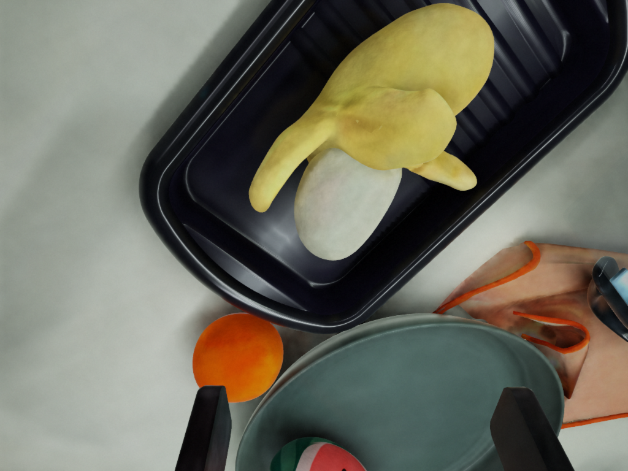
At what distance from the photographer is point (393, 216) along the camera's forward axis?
0.25 m

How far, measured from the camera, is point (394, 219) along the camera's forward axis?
0.25 metres

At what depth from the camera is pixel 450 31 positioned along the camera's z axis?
6.33 inches

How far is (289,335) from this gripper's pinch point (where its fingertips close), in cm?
16.4

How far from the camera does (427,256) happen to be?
0.23m

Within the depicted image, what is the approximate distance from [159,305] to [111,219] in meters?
0.06

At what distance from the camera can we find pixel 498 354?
1.019 feet

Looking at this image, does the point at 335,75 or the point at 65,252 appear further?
the point at 65,252

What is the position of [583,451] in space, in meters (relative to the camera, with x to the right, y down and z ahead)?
(0.266, 0.213, 0.398)

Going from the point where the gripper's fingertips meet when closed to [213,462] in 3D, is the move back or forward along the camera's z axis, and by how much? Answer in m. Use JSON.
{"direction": "back", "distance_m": 0.025}

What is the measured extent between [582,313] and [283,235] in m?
0.24

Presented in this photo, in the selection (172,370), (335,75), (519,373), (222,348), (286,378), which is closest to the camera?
(335,75)

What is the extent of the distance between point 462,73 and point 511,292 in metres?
0.17

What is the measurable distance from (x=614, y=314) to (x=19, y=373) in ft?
1.34

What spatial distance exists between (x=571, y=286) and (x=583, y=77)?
0.14 m

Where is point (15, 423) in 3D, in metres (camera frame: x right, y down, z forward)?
(-0.210, 0.132, 0.283)

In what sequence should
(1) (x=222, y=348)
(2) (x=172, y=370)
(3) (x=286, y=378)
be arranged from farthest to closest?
(2) (x=172, y=370) → (3) (x=286, y=378) → (1) (x=222, y=348)

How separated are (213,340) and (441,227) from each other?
0.15 m

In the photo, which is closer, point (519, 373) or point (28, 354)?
point (28, 354)

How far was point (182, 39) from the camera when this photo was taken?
0.19 metres

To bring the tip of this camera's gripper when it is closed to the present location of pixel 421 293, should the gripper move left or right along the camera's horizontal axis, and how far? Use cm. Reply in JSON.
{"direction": "right", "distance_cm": 6.1}

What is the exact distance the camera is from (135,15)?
0.19 meters

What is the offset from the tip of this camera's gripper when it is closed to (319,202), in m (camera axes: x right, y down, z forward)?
(-0.012, -0.057, 0.053)

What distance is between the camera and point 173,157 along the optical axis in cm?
18.7

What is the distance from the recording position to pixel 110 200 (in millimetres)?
224

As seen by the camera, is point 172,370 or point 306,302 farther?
point 172,370

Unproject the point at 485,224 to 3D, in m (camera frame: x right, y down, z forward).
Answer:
(0.113, -0.007, 0.265)
